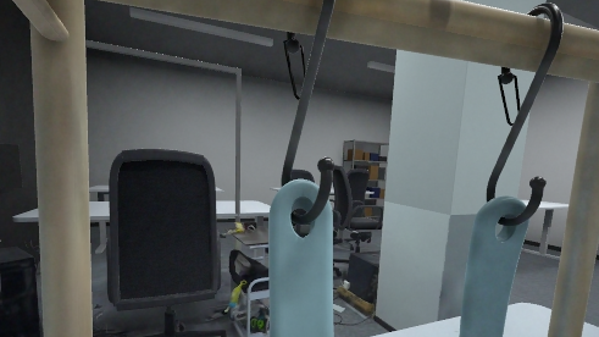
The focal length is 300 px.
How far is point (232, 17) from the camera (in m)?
0.103
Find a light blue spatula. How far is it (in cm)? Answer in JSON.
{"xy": [299, 307], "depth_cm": 9.5}
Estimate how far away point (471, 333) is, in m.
0.149
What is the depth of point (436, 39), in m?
0.116
